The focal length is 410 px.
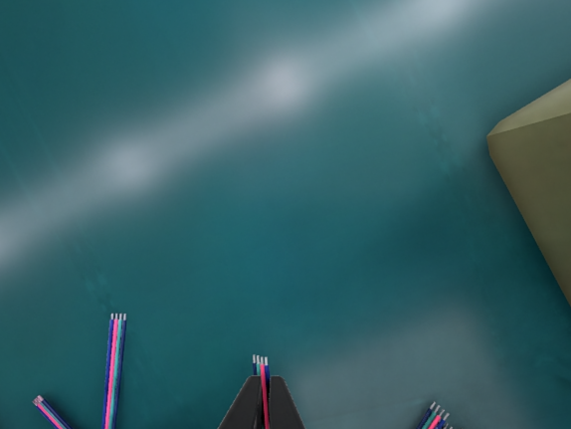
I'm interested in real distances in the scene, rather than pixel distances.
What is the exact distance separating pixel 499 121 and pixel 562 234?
0.127 ft

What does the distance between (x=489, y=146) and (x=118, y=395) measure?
0.143 metres

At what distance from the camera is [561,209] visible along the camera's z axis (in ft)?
0.363

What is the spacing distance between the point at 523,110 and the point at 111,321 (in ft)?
0.467

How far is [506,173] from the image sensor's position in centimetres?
12.7

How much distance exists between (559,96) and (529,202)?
0.031m

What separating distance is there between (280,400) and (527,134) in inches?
3.64

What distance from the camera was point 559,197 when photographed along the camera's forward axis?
0.357 ft

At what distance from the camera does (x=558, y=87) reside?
12.7 centimetres

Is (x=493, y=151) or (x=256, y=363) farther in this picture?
(x=493, y=151)

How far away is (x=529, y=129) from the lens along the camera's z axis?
108 millimetres

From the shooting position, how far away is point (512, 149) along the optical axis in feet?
0.384

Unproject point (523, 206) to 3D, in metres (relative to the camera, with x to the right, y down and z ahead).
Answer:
(0.074, -0.002, 0.127)

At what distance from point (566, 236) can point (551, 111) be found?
0.037 meters

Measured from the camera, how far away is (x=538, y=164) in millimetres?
110

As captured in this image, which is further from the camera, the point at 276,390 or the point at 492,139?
the point at 492,139

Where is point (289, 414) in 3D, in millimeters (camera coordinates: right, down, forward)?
(1, 41, 82)

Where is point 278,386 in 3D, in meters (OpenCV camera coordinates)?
(-0.002, 0.040, 0.095)

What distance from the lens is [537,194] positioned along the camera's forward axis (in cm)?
11.7

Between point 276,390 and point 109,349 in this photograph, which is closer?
point 276,390

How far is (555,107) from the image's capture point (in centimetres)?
10.1
